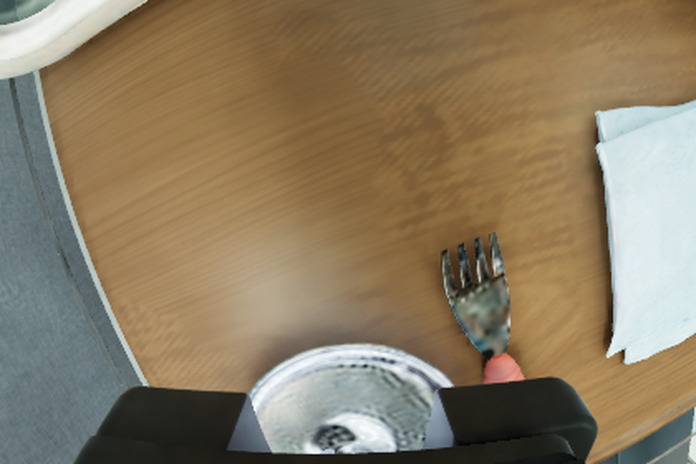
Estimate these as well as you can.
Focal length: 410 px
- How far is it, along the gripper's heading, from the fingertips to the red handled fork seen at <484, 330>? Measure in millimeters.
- 25 mm.
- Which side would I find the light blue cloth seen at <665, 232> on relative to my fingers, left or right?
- Right.
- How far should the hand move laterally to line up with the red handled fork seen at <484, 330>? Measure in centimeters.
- Right by 5.4 cm.
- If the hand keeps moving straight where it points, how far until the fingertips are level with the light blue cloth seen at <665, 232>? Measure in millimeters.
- 22 mm.
